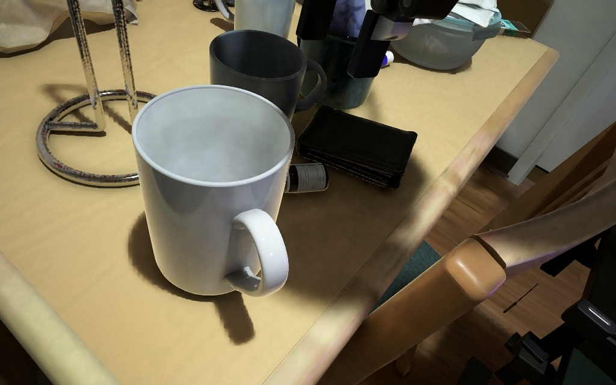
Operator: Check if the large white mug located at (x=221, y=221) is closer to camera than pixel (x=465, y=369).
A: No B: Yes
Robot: B: Yes
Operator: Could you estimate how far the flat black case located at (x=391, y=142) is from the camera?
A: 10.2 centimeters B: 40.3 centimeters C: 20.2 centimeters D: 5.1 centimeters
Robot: B: 40.3 centimeters
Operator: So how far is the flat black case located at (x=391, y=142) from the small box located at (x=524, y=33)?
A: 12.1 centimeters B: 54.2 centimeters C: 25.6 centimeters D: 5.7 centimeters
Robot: B: 54.2 centimeters
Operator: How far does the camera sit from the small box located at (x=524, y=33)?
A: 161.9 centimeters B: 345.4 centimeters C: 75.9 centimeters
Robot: C: 75.9 centimeters
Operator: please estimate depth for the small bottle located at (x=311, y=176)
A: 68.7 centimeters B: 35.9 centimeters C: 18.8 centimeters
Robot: B: 35.9 centimeters
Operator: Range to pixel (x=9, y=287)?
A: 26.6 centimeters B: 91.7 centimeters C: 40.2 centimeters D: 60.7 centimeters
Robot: A: 26.6 centimeters
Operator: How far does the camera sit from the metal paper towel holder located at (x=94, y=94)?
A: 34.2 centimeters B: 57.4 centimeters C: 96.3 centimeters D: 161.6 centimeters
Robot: A: 34.2 centimeters
